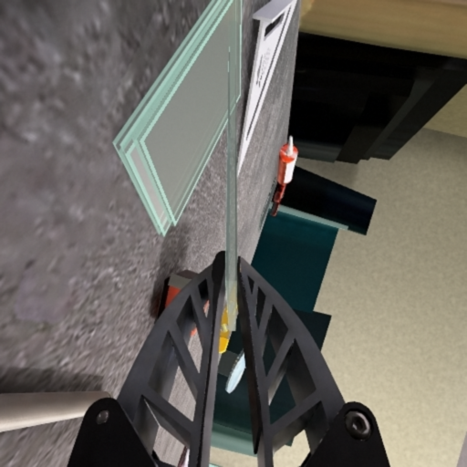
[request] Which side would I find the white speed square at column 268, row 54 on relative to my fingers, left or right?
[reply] That's right.
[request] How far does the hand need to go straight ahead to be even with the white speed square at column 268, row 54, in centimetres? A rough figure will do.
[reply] About 32 centimetres, forward only.
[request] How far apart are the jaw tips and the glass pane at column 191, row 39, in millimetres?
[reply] Around 144 millimetres, I'd say.
